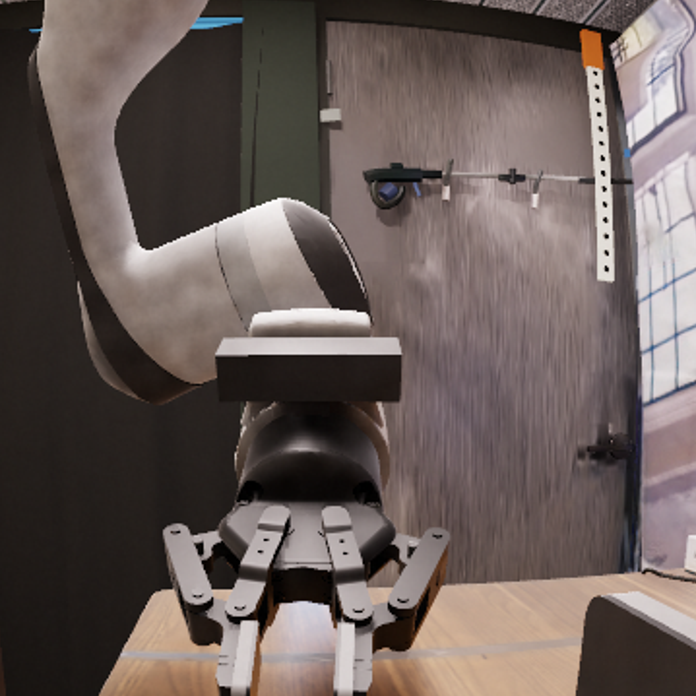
The depth of point (132, 30) is 358 millimeters.
The camera sees point (691, 31) at a depth of 866 millimeters.
Looking through the camera, point (660, 181) is about 971 millimeters away.
Point (161, 140) sits 1871 millimeters from the camera.
Along the camera's viewing axis, point (235, 156) is 1925 millimeters out.
The offset in depth of point (125, 508) relative to point (66, 107) is 1415 millimeters.
